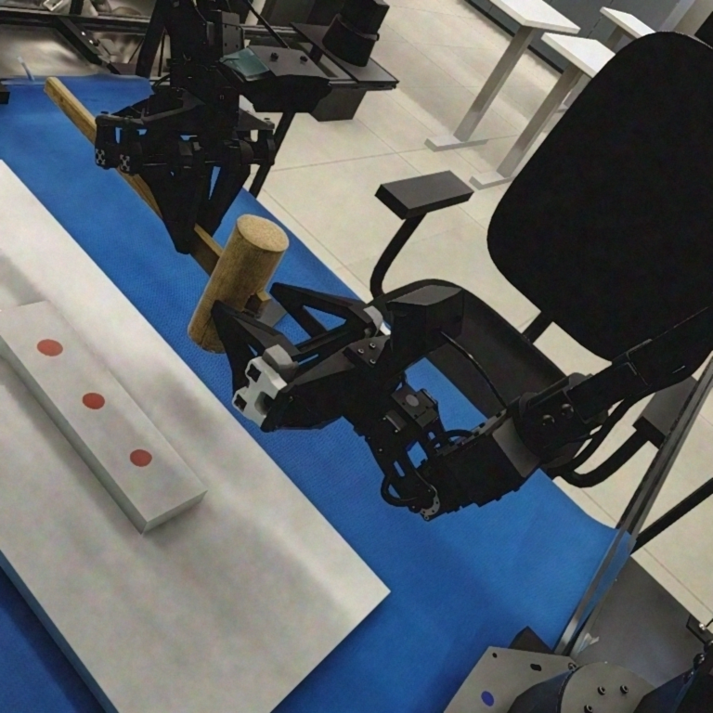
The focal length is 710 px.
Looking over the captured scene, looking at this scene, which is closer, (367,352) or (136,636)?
(136,636)

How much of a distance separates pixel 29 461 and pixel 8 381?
3.00 inches

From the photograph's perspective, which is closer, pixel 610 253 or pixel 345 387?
pixel 345 387

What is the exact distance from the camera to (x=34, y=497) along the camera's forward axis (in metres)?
0.493

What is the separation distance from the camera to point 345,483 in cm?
65.9

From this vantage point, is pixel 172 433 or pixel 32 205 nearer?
pixel 172 433

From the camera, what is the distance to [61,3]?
99.1cm

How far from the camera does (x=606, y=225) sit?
1399 mm

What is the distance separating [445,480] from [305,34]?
1178mm

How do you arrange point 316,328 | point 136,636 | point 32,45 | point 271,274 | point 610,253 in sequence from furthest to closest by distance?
1. point 610,253
2. point 32,45
3. point 316,328
4. point 271,274
5. point 136,636

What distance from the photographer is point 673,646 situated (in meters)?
0.713

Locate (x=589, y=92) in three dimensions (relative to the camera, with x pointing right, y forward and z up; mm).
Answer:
(449, 1368, 508)

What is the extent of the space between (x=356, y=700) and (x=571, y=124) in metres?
1.204

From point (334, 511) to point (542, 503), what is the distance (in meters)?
0.264

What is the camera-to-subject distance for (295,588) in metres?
0.539

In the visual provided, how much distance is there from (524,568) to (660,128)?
3.209ft

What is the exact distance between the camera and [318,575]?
556 millimetres

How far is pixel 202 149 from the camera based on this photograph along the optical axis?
0.545 metres

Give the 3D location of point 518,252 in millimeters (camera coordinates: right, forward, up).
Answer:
(341, 1494, 218)

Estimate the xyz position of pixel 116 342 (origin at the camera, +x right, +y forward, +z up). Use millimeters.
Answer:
(-212, 627, 13)

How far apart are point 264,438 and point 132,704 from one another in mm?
263

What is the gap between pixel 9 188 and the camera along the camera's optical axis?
701 mm

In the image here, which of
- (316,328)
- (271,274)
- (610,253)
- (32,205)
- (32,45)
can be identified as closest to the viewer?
(271,274)
